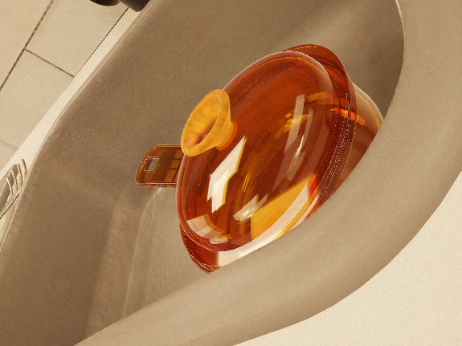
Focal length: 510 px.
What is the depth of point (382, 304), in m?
0.07
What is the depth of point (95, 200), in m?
0.31
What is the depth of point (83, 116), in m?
0.29
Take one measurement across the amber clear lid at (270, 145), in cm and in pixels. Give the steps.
Real span ≈ 7.2 cm
Opposite edges: (176, 212), (350, 91)
Span in pixels = √((350 - 176)² + (212 - 91)²) = 212 px
